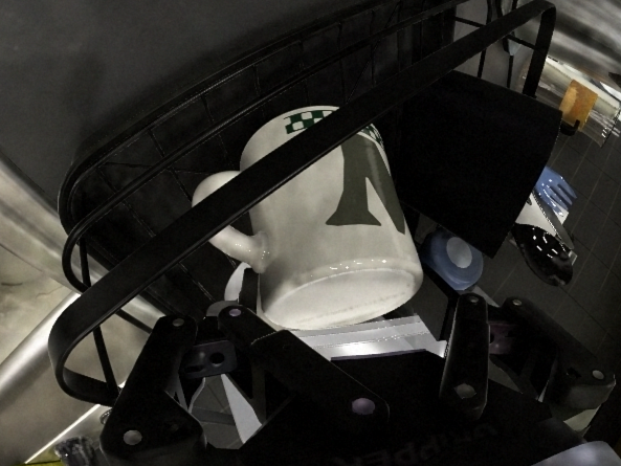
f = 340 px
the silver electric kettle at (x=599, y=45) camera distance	27 cm
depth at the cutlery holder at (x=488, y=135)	20 cm
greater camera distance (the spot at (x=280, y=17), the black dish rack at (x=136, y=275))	the spot at (x=280, y=17)
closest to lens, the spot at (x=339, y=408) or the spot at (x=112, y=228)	the spot at (x=339, y=408)
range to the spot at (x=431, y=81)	10 cm
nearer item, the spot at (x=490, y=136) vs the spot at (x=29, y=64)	the spot at (x=29, y=64)
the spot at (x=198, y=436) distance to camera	6 cm
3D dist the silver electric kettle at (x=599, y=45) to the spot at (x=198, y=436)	51 cm
